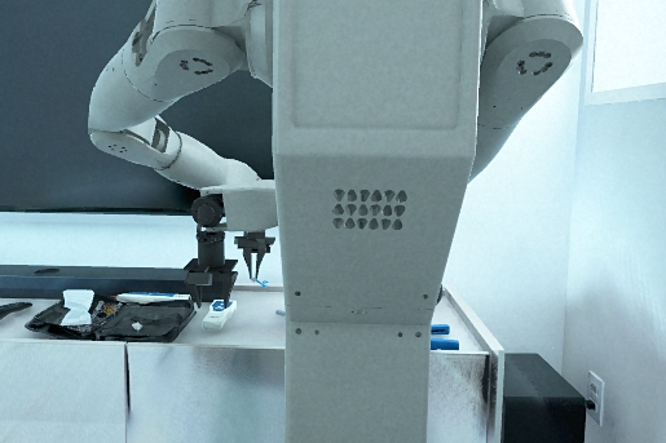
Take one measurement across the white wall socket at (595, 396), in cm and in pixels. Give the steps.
Real size ≈ 12.8 cm
Edge pixels: (594, 420), (597, 374)
Apparent size = √((597 − 594)² + (420 − 374)²) = 46 px
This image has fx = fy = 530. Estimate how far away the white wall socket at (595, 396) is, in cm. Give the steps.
Distance = focal length × real size ÷ apparent size = 530 × 12.8 ÷ 46 = 147.5 cm
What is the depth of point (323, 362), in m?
0.669
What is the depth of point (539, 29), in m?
0.634
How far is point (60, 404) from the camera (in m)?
1.052
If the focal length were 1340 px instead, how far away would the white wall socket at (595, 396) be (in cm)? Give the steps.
Distance = focal length × real size ÷ apparent size = 1340 × 12.8 ÷ 46 = 372.9 cm
